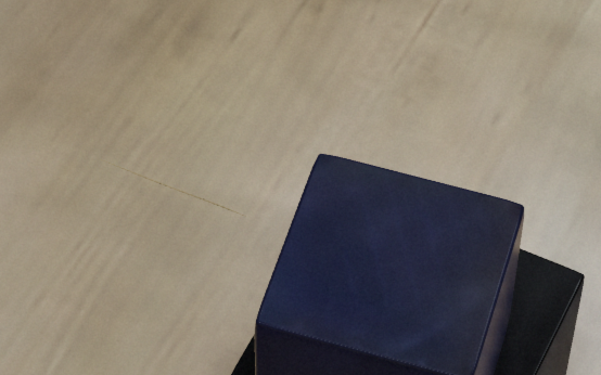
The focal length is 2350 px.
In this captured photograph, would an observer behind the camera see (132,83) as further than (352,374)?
Yes

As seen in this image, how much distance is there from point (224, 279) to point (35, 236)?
0.183 feet

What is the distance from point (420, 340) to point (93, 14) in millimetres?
241

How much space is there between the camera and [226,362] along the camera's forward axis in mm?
646

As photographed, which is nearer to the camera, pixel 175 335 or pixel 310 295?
pixel 310 295

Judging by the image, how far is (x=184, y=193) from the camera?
67.9cm

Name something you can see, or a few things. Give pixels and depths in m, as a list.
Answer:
- dark blue block [357,251]: 0.525 m

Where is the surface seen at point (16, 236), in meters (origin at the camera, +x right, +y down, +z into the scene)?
(-0.081, 0.014, 0.670)

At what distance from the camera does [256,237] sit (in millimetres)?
670

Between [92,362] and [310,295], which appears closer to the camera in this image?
[310,295]

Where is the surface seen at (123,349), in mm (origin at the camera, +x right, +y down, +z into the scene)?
(-49, 45, 648)

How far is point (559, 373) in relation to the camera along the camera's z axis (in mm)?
607

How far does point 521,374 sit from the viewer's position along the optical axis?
1.855 ft

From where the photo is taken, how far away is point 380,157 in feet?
2.255

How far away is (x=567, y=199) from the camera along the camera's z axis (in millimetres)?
679

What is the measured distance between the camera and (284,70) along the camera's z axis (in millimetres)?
706

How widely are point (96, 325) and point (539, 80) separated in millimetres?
156

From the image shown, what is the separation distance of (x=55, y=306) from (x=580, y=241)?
15.0cm
